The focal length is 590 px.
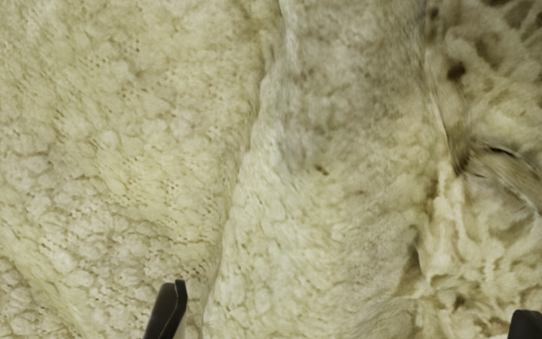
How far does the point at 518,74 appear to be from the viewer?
0.22m

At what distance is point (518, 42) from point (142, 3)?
0.15 meters

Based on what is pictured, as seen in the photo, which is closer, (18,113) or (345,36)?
(345,36)

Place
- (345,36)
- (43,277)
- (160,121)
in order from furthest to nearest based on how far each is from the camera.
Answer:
(43,277), (160,121), (345,36)

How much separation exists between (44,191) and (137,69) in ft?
0.26

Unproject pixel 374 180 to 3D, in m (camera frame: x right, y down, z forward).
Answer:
(0.038, 0.004, 0.215)

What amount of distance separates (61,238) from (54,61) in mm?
84

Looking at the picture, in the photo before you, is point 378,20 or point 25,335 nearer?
point 378,20

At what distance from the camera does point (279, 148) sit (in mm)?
216

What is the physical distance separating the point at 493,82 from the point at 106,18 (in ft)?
0.51

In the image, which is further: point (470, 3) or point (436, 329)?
point (436, 329)

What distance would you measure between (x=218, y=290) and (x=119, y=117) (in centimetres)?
8.8

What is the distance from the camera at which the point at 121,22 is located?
0.25 metres

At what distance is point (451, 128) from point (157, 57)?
0.13 metres

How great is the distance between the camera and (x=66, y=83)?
26.7cm

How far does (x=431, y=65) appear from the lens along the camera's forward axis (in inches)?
8.39

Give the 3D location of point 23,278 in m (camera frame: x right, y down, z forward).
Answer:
(-0.129, 0.057, 0.306)

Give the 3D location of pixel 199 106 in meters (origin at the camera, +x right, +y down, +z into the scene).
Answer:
(-0.032, -0.028, 0.267)

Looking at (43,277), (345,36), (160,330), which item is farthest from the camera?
(43,277)

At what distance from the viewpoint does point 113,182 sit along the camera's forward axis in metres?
0.28

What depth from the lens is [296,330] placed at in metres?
0.24

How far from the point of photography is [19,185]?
278 millimetres

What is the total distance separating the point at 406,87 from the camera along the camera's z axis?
213 mm
